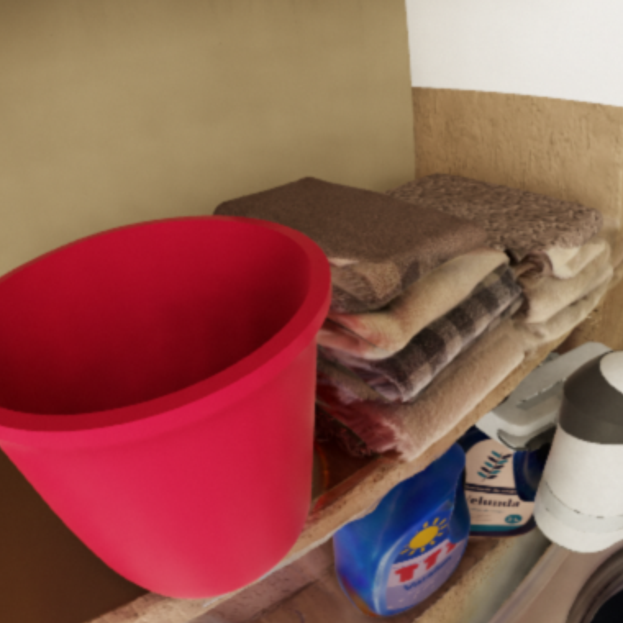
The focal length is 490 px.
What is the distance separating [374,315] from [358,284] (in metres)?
0.02

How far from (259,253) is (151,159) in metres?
0.25

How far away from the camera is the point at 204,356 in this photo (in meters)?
0.36

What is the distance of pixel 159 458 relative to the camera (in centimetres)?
17.3

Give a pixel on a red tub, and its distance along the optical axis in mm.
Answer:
(186, 482), 186 mm

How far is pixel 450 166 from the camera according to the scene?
67.7 cm

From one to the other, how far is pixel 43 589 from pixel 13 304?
19.1cm

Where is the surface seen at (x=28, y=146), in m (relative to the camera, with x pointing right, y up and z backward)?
(-0.270, 0.150, -0.395)

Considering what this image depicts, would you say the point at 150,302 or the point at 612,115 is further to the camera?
the point at 612,115

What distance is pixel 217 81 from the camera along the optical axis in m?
0.49

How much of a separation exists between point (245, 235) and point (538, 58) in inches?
17.67

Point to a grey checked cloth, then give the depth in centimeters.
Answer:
[471, 330], 34.1 centimeters

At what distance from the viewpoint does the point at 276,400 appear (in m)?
0.20

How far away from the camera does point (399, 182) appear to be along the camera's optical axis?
71.9cm

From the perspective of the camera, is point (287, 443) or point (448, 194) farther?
point (448, 194)

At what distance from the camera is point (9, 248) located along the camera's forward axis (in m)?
0.42

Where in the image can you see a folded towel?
(368, 412)

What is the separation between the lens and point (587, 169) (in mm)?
511

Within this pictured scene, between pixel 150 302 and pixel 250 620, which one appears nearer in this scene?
pixel 150 302

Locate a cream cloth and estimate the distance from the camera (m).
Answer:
(469, 276), 0.343 m

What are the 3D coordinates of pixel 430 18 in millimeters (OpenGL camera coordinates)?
(169, 402, -584)
